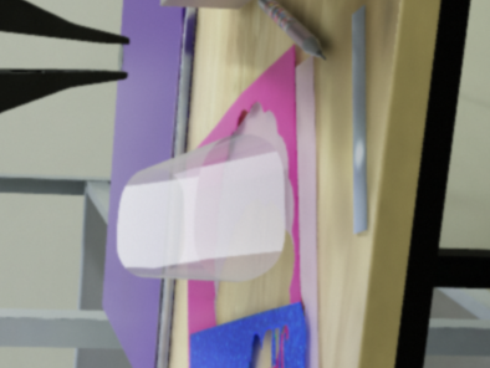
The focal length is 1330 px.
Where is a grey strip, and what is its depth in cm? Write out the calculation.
Pixel: (358, 126)
Edges: (358, 8), (360, 232)
Size in the image = sqrt((360 - 358)**2 + (232 - 8)**2) = 224 px
Physical size ~ 11.6 cm
Depth = focal length * physical size / size in the image = 1330 * 11.6 / 224 = 68.9 cm
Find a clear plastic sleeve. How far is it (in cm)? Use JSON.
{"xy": [224, 213], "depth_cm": 95.4}
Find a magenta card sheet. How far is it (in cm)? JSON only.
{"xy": [270, 87], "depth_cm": 84.3}
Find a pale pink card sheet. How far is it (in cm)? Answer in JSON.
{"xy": [301, 98], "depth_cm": 78.5}
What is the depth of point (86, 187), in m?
2.43
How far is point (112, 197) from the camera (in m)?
1.41
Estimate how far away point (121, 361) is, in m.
2.02
